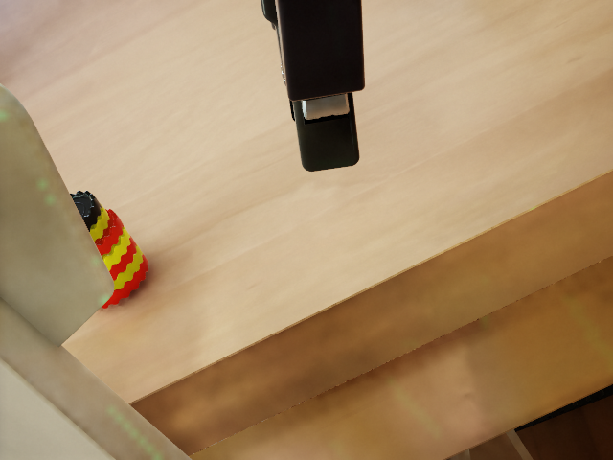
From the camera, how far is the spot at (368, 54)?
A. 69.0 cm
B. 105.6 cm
A
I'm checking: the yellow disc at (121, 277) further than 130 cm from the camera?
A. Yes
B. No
B
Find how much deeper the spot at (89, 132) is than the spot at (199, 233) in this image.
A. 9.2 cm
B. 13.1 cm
B
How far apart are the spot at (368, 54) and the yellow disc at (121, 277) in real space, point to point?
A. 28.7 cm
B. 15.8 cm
B
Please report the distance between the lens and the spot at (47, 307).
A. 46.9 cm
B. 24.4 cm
A
